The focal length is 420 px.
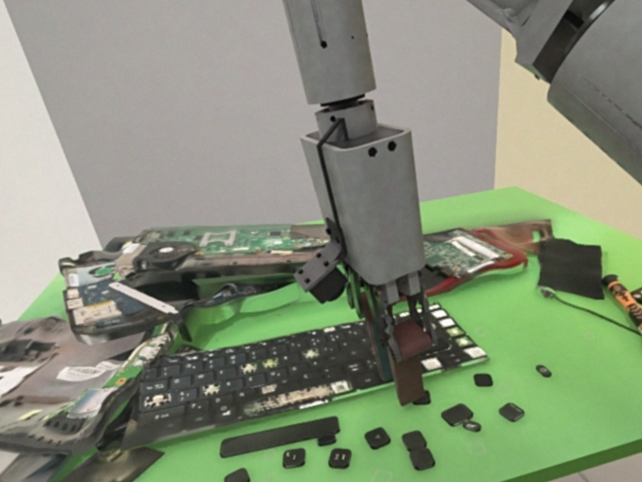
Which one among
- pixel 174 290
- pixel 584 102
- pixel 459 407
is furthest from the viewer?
pixel 174 290

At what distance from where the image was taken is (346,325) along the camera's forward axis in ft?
1.432

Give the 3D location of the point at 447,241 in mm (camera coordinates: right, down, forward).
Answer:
(172, 2, 558)

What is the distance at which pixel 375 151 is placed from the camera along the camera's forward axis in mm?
215

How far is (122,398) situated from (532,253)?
49.6 cm

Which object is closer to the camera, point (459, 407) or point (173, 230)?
point (459, 407)

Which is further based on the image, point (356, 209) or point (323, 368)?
point (323, 368)

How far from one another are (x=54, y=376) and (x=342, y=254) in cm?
34.2

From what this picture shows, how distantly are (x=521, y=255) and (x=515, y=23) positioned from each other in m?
0.382

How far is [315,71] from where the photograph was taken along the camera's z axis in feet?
0.740

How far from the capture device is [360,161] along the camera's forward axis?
8.44 inches

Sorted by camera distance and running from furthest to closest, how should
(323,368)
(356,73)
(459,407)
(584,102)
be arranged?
(323,368) → (459,407) → (356,73) → (584,102)

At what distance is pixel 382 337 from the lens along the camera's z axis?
27.7cm

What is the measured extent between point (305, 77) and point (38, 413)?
0.356m

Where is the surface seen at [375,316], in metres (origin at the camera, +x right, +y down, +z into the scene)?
(0.037, 0.051, 0.276)

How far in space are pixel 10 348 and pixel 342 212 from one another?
0.457 metres

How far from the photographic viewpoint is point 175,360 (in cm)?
40.4

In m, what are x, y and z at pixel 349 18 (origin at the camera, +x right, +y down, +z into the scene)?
(0.015, -0.108, 0.216)

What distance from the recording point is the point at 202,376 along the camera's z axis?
0.383 metres

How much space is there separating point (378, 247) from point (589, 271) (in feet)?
1.219

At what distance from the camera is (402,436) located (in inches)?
11.63

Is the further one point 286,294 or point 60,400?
point 286,294

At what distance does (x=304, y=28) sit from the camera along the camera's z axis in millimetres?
219
